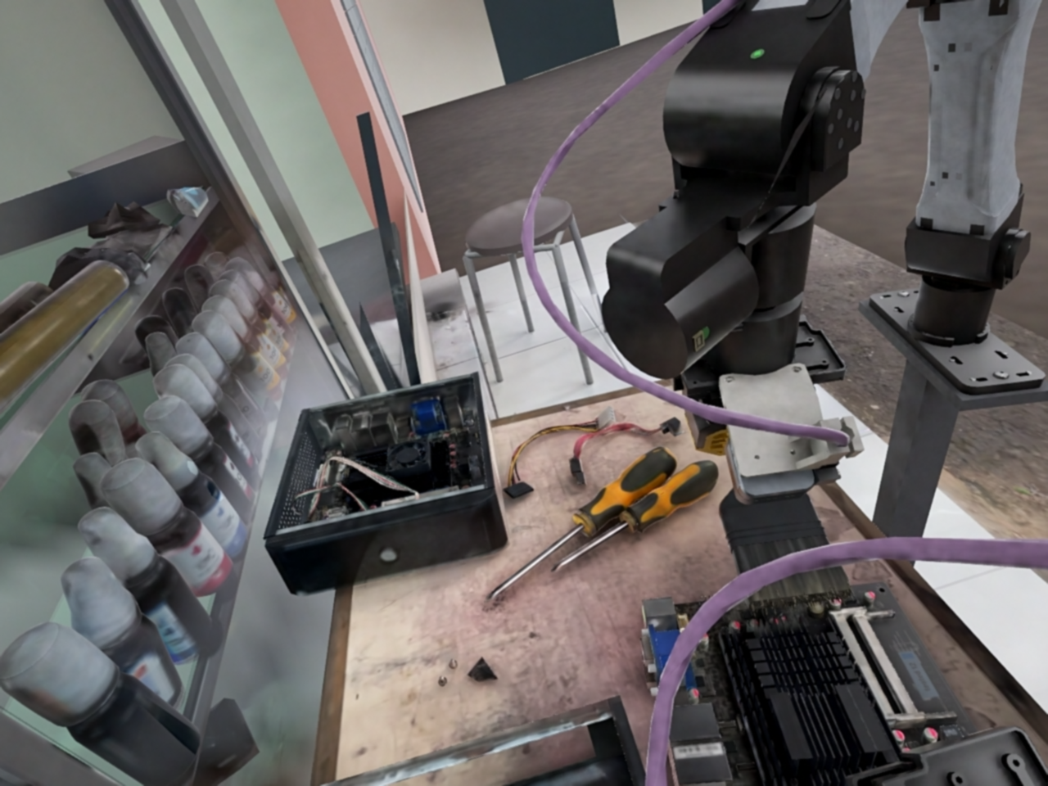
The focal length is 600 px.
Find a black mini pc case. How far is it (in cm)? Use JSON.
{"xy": [387, 456], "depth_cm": 57.8}
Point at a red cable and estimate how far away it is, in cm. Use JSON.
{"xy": [669, 424], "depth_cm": 57.9}
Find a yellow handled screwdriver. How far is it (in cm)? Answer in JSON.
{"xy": [690, 483], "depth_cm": 50.7}
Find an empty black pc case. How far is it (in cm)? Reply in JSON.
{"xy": [609, 741], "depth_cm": 34.5}
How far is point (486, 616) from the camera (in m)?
0.46
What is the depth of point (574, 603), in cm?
45.5
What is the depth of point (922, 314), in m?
0.61
